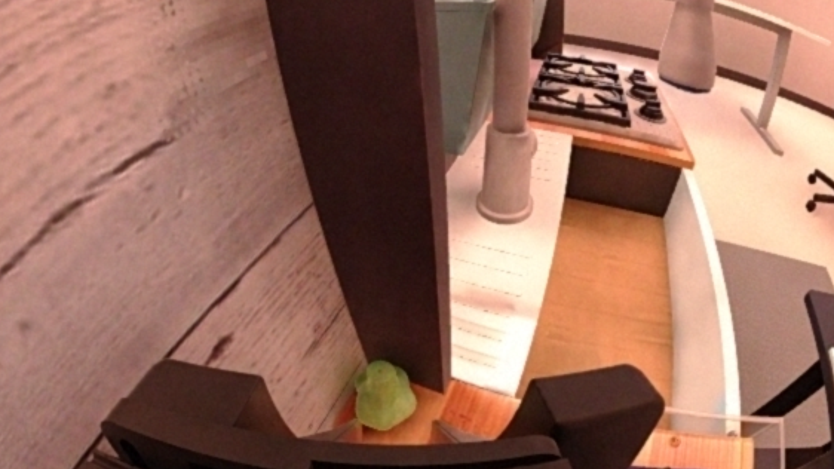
Q: Up or down, and how much, to bring the fingers in line with the surface at (643, 215) in the wrist camera picture?
A: up by 1.0 cm
Q: Camera-to-green toy vegetable range?
A: 15.1 cm
Q: Please say if the surface at (466, 94) is on the left or right of the tool.
A: right
Q: How far does the hand need to go straight ahead to be even with the surface at (466, 94)?
A: 14.6 cm
Q: wrist camera vertical offset from the gripper axis to the surface at (466, 94)
A: up by 14.1 cm
